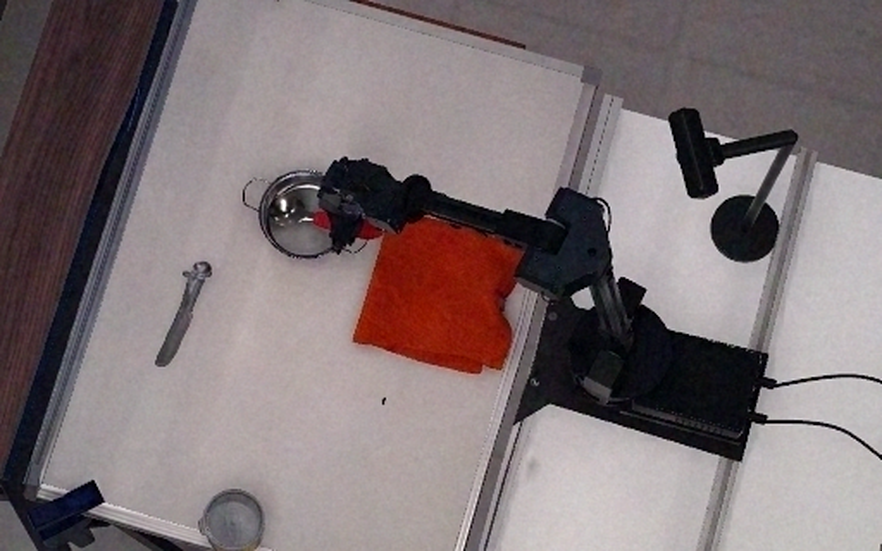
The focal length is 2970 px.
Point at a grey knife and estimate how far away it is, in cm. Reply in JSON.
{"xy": [195, 274], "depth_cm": 321.1}
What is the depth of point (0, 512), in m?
3.883
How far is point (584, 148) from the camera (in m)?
4.040
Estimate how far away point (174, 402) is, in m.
3.180
